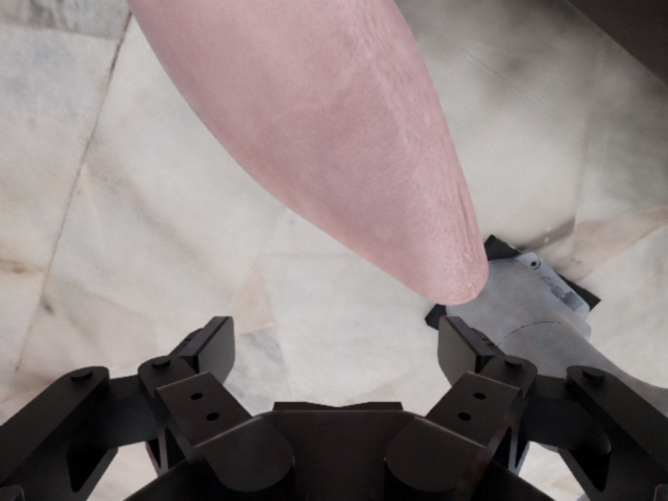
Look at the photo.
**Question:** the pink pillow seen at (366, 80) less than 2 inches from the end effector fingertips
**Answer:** no

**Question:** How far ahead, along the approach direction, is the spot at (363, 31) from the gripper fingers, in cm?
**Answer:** 3.5 centimetres

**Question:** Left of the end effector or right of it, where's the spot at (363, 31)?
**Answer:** right

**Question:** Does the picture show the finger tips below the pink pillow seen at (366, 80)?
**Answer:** yes

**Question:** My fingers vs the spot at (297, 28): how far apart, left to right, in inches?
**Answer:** left by 0.7 inches

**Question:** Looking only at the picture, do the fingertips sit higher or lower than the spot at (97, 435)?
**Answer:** higher

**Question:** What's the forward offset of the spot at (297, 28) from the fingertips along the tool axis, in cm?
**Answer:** 3.6 centimetres

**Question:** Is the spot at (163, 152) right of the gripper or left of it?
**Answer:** left

